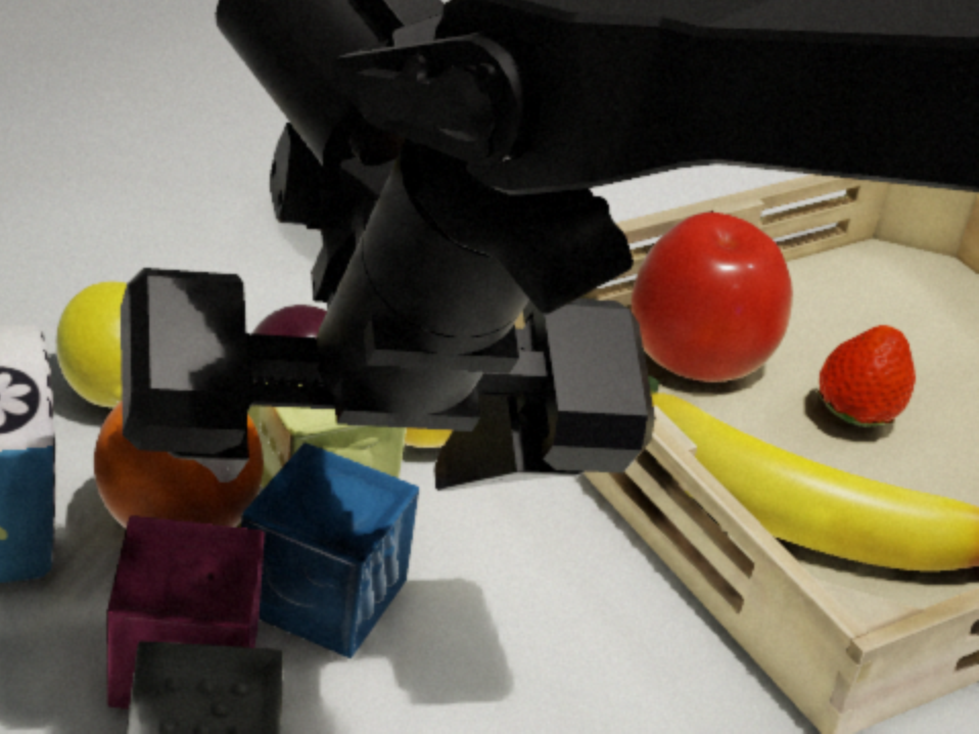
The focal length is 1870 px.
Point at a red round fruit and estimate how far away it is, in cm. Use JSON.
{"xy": [714, 299], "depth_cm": 88.0}
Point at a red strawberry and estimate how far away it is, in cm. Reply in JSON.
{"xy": [863, 369], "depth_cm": 87.4}
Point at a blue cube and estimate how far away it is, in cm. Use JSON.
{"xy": [332, 501], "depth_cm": 75.8}
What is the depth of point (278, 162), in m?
0.657
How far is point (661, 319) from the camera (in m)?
0.896
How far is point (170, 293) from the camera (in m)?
0.635
